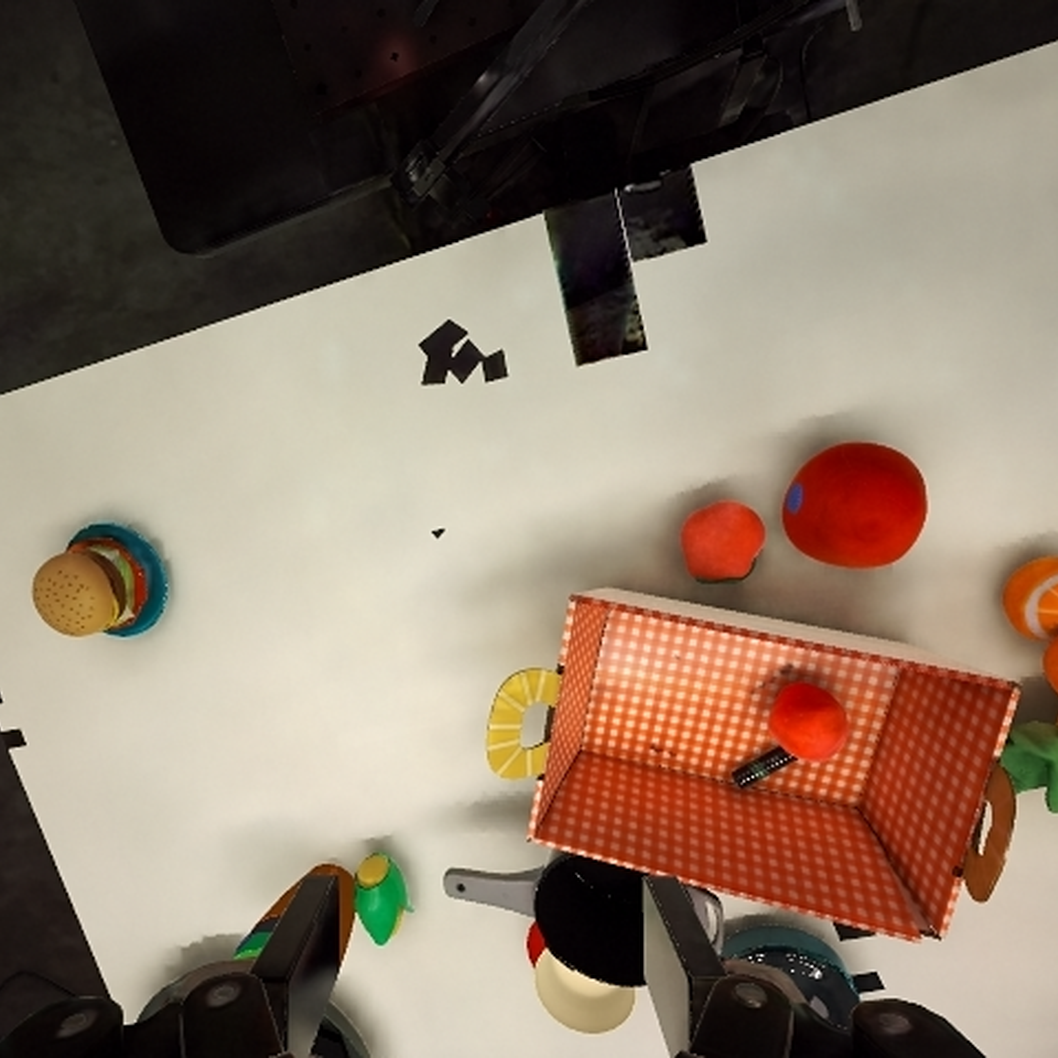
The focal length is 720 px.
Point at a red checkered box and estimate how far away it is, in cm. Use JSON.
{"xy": [624, 732], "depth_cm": 55.3}
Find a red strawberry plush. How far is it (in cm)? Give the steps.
Position in the image: (715, 545)
Edge pixels: (722, 500), (722, 584)
Span in pixels = 584 - 500 = 84 px
Actual span ≈ 5.6 cm
Depth = focal length * actual span / span in pixels = 720 * 5.6 / 84 = 48.0 cm
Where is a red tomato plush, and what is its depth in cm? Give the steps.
Position in the image: (843, 508)
Edge pixels: (855, 443), (855, 568)
Span in pixels = 568 - 443 = 125 px
Actual span ≈ 7.8 cm
Depth = focal length * actual span / span in pixels = 720 * 7.8 / 125 = 44.9 cm
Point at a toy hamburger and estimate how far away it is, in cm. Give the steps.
Position in the image: (91, 602)
Edge pixels: (43, 564), (104, 625)
Span in pixels = sqrt((104 - 43)^2 + (625 - 564)^2) = 86 px
Actual span ≈ 6.5 cm
Depth = focal length * actual span / span in pixels = 720 * 6.5 / 86 = 54.4 cm
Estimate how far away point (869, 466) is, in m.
0.432
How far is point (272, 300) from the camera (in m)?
1.331
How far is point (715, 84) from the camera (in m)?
1.127
